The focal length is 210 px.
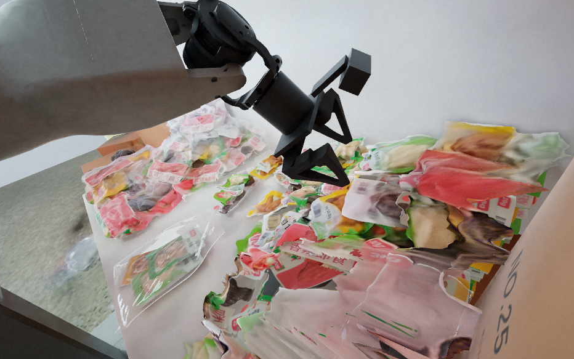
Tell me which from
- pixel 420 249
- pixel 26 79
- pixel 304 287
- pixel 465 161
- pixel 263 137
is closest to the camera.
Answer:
pixel 26 79

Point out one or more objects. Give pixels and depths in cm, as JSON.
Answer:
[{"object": "clear plastic bag", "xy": [195, 241], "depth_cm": 49.1}, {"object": "filled clear bag", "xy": [136, 215], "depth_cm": 61.3}]

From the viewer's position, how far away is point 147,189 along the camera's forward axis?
2.339ft

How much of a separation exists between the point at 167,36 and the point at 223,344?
385 millimetres

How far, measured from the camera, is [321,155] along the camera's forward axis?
0.233 m

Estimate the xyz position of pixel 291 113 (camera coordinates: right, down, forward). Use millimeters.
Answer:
(5, -77, 249)

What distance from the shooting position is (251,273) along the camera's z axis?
0.359 meters

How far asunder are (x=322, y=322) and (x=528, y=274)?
0.181 m

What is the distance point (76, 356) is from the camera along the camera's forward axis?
648 millimetres

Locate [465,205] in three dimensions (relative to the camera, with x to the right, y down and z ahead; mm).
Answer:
(225, 32, 264)

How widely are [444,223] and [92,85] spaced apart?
0.399 meters

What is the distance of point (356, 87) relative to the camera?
0.687 ft

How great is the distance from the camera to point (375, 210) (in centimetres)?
32.3

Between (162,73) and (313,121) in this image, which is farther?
(313,121)

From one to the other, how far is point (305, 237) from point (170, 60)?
300 millimetres

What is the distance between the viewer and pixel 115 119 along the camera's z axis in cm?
20.7

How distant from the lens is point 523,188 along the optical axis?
27.2 cm

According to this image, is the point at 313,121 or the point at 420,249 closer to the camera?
the point at 313,121
